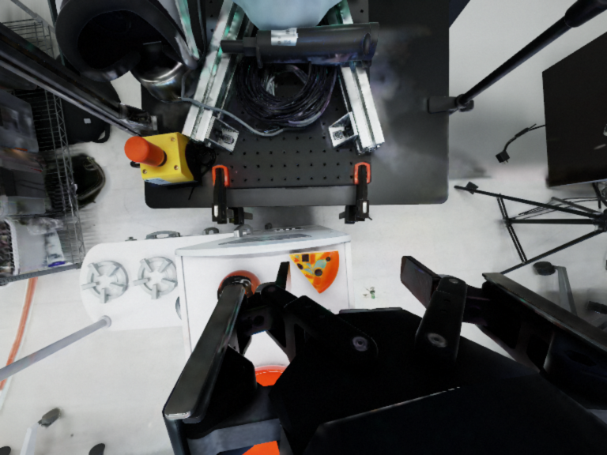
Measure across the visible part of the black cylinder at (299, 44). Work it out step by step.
Actual size ~ 24.4 cm
Edges: (220, 45), (376, 44)
Size in pixels = sqrt((376 - 220)**2 + (45 - 44)**2) = 156 px
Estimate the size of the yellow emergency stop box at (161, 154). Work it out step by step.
Actual size ~ 9.7 cm
Edges: (160, 134), (165, 187)
Size in pixels = sqrt((165 - 160)**2 + (187 - 134)**2) = 53 px
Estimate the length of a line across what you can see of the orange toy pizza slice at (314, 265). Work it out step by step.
Actual size ~ 5.5 cm
Edges: (313, 251), (317, 291)
Size in pixels = sqrt((317 - 313)**2 + (291 - 251)**2) = 40 px
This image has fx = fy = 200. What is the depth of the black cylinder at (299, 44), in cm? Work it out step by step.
Distance from the camera = focal length * actual size / size in pixels = 200 * 24.4 / 156 = 31.3 cm
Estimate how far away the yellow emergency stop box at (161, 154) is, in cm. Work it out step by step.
Distance from the camera = focal length * actual size / size in pixels = 200 * 9.7 / 53 = 36.6 cm
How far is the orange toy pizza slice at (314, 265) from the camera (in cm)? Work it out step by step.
Distance from the camera = focal length * actual size / size in pixels = 200 * 5.5 / 40 = 27.5 cm
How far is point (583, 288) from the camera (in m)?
1.116
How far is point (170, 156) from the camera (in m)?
0.334
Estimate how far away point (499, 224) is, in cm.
110.5
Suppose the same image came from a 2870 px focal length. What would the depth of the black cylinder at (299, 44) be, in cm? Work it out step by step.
Distance from the camera = focal length * actual size / size in pixels = 2870 * 24.4 / 156 = 448.9 cm
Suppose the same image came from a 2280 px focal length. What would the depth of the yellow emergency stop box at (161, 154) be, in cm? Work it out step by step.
Distance from the camera = focal length * actual size / size in pixels = 2280 * 9.7 / 53 = 417.3 cm
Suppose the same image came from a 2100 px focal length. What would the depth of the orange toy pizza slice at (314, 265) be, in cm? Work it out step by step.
Distance from the camera = focal length * actual size / size in pixels = 2100 * 5.5 / 40 = 288.8 cm
